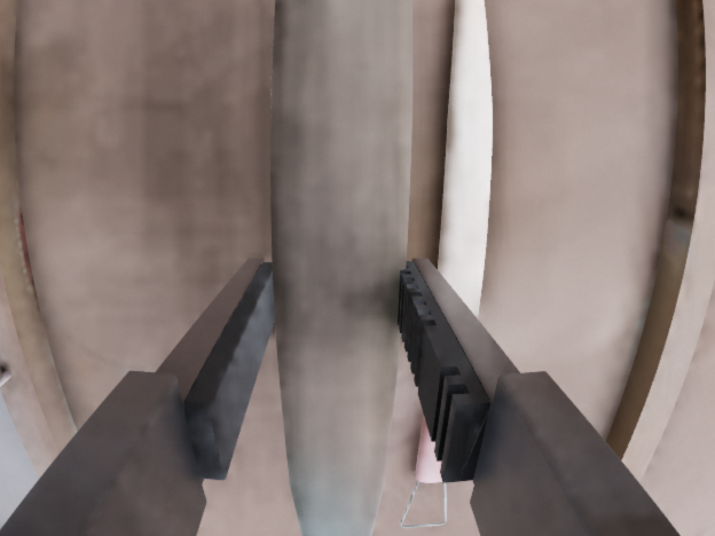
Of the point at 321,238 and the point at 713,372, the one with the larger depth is the point at 713,372.
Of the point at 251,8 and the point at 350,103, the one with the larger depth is the point at 251,8.
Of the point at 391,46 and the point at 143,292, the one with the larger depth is the point at 143,292.
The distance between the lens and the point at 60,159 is 12.3 centimeters.
